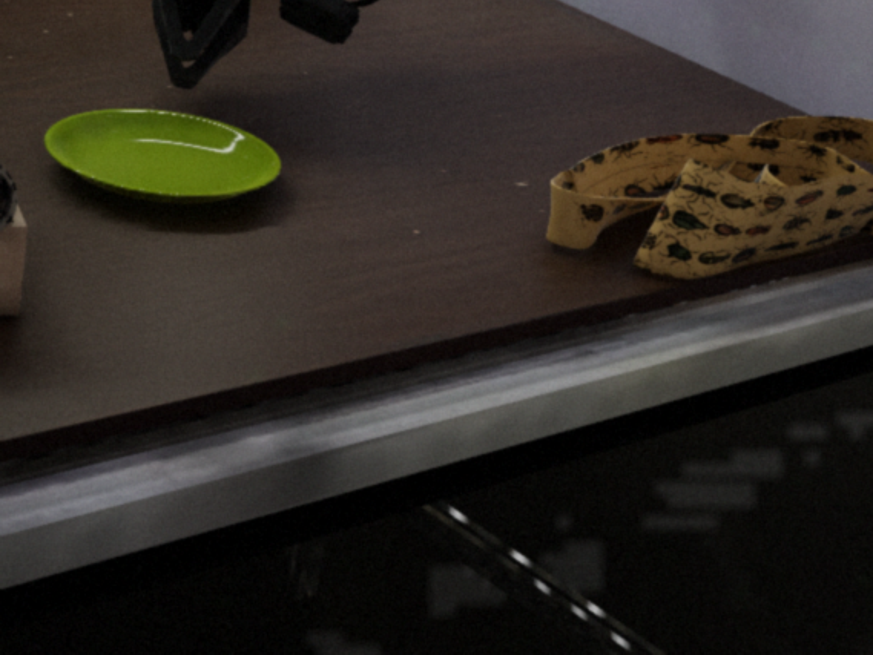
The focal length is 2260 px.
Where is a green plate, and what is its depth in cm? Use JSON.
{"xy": [144, 171], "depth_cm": 146.5}
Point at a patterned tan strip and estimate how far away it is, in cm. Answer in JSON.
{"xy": [770, 217], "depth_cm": 148.9}
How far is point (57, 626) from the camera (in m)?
2.329
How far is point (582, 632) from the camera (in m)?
2.201
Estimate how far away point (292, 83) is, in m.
1.697
